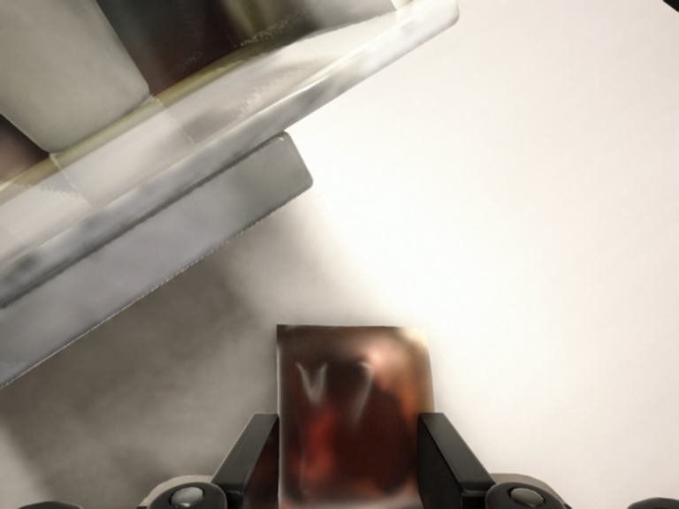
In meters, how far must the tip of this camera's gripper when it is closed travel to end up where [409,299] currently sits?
0.05

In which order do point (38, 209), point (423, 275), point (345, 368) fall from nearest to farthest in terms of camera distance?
point (38, 209) < point (345, 368) < point (423, 275)

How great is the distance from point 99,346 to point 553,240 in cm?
15.5

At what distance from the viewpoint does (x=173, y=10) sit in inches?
4.84

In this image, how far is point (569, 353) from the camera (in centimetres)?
12.1

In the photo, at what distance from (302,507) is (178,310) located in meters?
0.07

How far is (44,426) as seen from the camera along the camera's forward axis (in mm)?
116

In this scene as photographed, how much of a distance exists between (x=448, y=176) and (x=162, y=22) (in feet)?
0.36

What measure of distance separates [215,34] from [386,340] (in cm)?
11.8

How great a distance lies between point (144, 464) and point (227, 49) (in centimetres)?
13.9

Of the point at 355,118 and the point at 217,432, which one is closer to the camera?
the point at 217,432

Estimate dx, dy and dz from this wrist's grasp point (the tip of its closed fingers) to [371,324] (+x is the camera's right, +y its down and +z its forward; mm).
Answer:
(8, -31, 19)

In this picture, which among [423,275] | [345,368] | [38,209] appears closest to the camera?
[38,209]

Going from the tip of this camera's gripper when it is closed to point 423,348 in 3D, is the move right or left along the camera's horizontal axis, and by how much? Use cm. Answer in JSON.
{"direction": "right", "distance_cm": 2.3}

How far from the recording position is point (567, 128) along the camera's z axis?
5.43 inches

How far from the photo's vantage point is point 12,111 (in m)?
0.10

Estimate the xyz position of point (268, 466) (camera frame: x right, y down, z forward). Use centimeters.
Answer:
(-1.6, 4.9, 8.7)

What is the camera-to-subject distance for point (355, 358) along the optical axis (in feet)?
0.34

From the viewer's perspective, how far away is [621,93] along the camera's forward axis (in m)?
0.14

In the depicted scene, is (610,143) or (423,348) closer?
(423,348)

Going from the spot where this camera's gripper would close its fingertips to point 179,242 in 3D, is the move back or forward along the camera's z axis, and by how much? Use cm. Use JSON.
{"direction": "back", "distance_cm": 6.6}

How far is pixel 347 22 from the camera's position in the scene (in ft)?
0.18

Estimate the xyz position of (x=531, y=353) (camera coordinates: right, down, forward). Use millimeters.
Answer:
(62, 32, 121)

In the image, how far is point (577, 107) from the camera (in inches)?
5.50

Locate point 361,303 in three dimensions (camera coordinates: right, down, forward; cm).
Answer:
(0.7, 1.6, 12.4)
